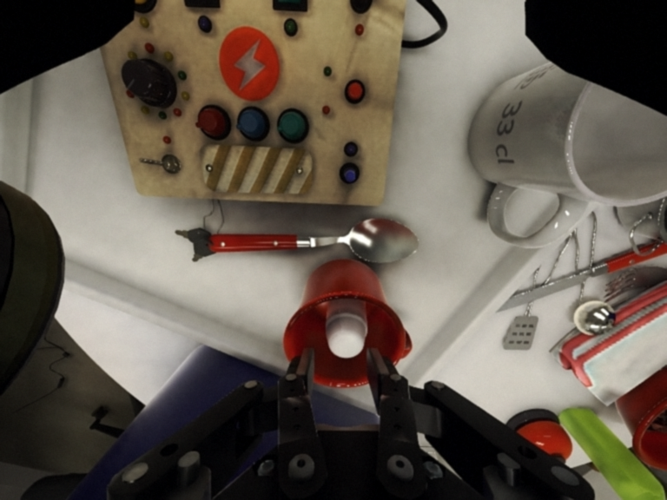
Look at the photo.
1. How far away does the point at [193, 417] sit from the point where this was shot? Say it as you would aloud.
One hundred ninety-three millimetres
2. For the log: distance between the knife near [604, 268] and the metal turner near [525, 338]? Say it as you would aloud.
One hundred two millimetres
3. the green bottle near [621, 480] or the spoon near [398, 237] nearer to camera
The spoon
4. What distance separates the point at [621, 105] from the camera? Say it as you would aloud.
One hundred fifty-four millimetres
